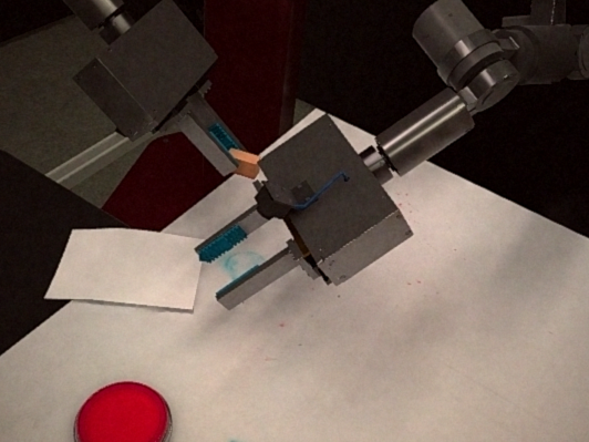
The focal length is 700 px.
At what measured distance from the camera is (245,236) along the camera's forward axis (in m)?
0.674

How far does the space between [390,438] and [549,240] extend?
35.1 centimetres

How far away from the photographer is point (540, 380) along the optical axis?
0.695m

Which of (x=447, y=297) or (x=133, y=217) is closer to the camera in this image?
(x=447, y=297)

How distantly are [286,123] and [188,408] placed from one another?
28.12 inches

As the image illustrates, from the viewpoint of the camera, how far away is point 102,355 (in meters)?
0.669

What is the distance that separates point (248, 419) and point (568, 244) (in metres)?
0.453

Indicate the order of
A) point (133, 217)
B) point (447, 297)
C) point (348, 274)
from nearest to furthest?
point (348, 274) → point (447, 297) → point (133, 217)

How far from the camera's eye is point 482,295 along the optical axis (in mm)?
771

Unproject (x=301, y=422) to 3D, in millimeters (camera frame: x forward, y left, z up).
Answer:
(637, -7, -182)

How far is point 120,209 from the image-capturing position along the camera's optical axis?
4.539 ft

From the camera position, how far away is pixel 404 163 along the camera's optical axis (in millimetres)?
623

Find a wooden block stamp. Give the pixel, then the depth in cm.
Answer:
(248, 165), 75.9 cm

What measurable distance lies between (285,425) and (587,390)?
1.004ft

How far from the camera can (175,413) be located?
2.072 ft

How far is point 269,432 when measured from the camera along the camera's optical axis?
627mm

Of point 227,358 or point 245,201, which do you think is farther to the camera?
point 245,201

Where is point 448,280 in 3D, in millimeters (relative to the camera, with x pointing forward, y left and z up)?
(782, -173, -67)
